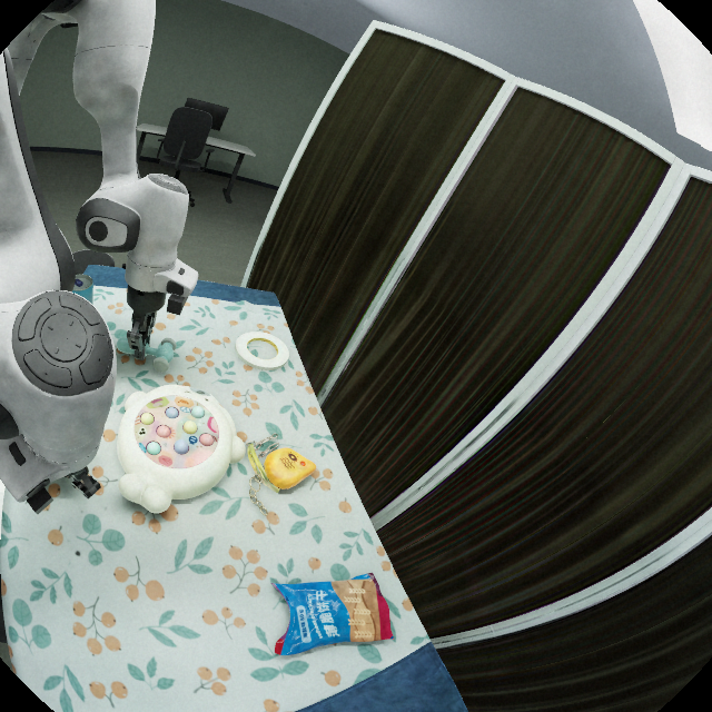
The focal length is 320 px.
> At what distance from the camera does the white toy at (156,432) appear (cm)? Format: JSON
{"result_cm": 41.7}
> From where this photo was taken, how far away is the orange yellow toy at (279,461) (cm)? Format: JSON
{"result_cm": 50.9}
> Camera-to-white tape roll at (283,350) range (cm)? Format: JSON
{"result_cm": 77.1}
